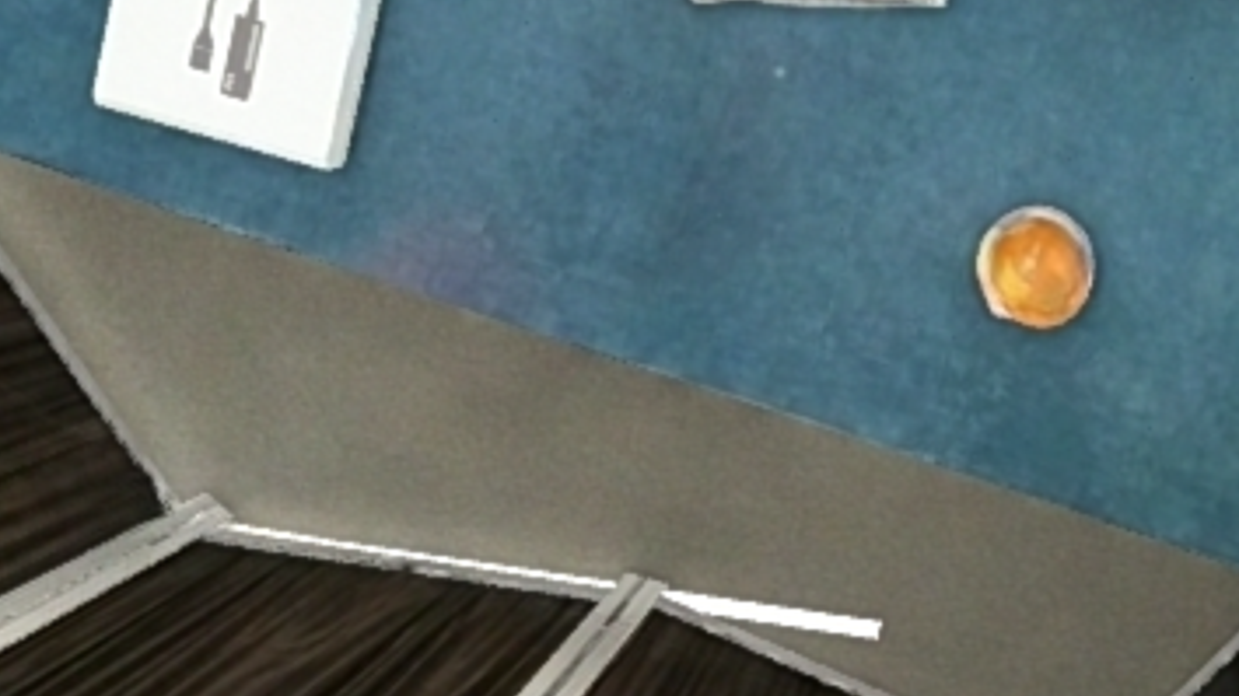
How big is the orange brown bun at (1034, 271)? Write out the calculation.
Actual span ≈ 9.2 cm
Edge pixels: (1034, 206), (1034, 324)
Span in pixels = 324 − 206 = 118 px
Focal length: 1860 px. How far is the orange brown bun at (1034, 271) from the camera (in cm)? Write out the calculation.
Distance from the camera = focal length × actual span / span in pixels = 1860 × 9.2 / 118 = 145.0 cm
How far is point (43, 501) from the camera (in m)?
2.09
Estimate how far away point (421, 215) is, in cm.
151.5
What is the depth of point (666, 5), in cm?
146.3
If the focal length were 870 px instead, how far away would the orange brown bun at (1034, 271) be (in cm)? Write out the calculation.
Distance from the camera = focal length × actual span / span in pixels = 870 × 9.2 / 118 = 67.8 cm
